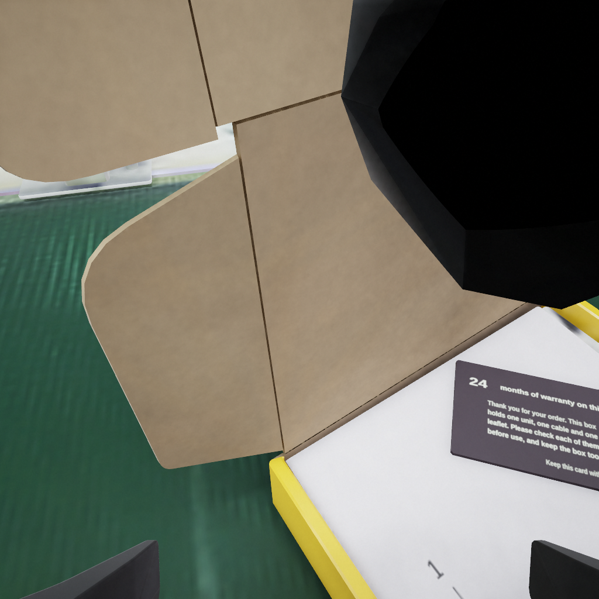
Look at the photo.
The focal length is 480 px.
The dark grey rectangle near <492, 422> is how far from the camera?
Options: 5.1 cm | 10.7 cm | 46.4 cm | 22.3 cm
22.3 cm
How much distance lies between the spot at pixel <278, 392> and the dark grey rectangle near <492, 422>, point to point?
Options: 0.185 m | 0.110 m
0.110 m
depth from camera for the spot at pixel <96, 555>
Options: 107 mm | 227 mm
227 mm
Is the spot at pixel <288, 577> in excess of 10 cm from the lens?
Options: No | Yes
Yes
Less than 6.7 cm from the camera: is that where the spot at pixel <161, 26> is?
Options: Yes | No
No
